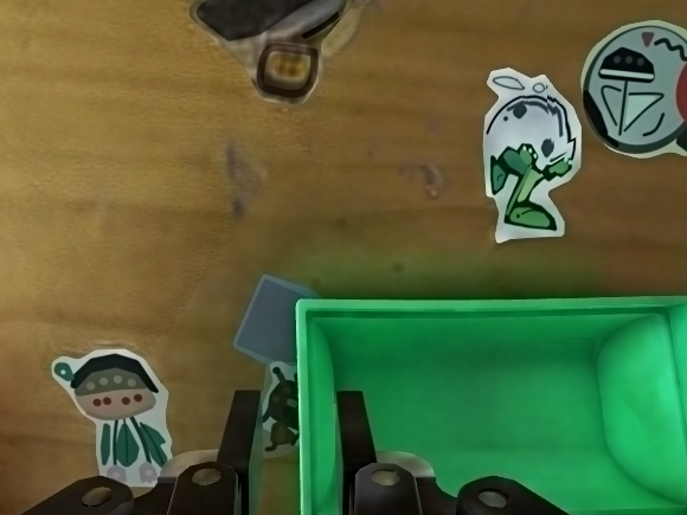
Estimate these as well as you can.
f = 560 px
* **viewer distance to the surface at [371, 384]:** 8.7 inches
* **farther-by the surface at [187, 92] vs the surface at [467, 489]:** 3.7 inches
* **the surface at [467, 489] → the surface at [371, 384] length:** 4.7 inches
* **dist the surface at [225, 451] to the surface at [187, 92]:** 5.2 inches
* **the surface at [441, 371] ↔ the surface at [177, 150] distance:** 5.3 inches
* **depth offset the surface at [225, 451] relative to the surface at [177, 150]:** -3.3 inches
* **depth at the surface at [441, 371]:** 8.9 inches
